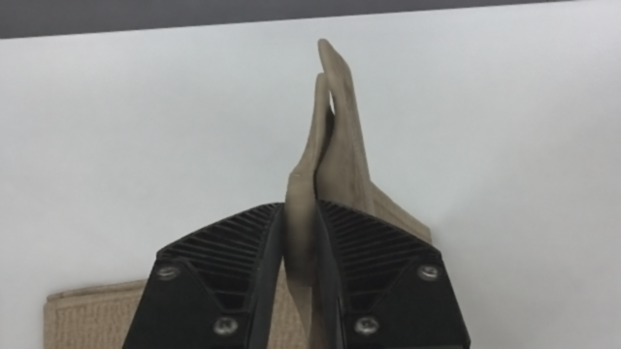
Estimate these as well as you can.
The range from the camera to the point at (576,149) is 0.580 m.
A string stretched from the point at (452,173) to the point at (393,122) would measure 0.080 m.
The point at (240,190) sits deeper in the scene than the point at (510,342), by 0.084 m.
